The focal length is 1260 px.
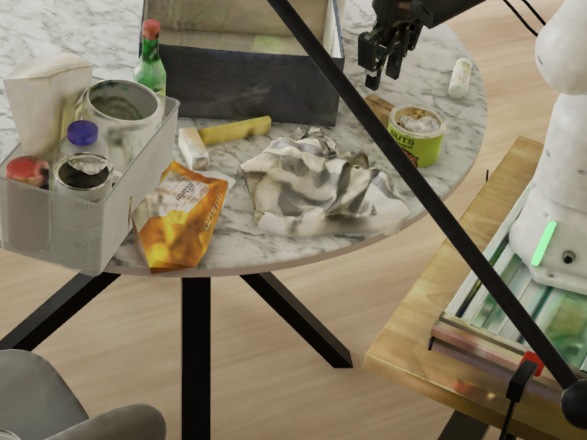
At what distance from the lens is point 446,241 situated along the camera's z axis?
1790mm

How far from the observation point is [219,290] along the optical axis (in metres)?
2.75

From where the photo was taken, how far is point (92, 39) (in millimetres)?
2072

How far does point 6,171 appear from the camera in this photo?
1558 mm

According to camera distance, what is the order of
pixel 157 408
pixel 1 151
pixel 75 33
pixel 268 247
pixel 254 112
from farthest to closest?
pixel 157 408 > pixel 75 33 > pixel 254 112 > pixel 1 151 > pixel 268 247

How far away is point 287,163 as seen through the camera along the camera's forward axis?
5.671ft

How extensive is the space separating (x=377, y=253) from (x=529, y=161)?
964mm

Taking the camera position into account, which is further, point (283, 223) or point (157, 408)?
point (157, 408)

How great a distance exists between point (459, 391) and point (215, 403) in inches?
39.37

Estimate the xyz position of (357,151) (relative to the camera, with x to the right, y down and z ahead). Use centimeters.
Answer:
(9.6, -10.2, 189.4)

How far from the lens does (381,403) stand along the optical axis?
252.7 cm

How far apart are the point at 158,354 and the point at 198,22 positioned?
76.6 cm

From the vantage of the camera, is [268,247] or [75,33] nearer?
[268,247]

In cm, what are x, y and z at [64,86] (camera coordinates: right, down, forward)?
(-29.6, -17.2, 162.5)

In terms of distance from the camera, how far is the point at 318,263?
2856 millimetres

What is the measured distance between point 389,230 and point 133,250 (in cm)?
35.8

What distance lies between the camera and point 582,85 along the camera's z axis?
147.2 cm
